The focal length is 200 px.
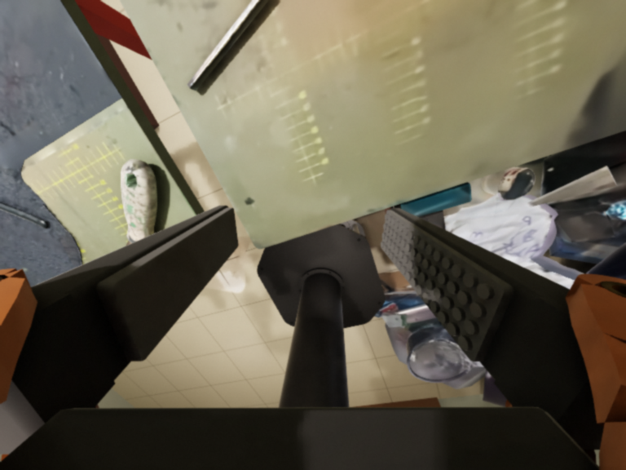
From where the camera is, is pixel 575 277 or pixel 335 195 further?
pixel 575 277

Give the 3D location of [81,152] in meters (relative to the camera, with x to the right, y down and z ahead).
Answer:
(-0.250, -0.090, 0.216)

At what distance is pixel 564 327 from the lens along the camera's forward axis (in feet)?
0.10

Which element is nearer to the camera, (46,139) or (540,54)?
(540,54)

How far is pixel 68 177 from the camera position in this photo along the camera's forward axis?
0.23 meters

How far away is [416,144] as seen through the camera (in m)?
0.19

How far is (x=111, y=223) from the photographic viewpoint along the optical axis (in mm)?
249

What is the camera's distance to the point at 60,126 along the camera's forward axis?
0.21 m

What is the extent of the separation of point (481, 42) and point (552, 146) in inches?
4.38

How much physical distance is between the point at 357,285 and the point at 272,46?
2.531 feet

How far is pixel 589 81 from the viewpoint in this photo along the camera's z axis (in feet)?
0.52

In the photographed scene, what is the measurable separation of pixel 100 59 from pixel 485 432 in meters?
0.32

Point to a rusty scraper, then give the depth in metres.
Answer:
(136, 188), 0.203 metres

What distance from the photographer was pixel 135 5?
0.533ft

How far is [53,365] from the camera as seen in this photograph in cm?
3.1

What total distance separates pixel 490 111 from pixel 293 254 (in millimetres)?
675

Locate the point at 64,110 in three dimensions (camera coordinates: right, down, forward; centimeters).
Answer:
(-24.8, -12.4, 20.0)

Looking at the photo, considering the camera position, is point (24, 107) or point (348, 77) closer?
point (348, 77)

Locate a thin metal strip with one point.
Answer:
(235,34)
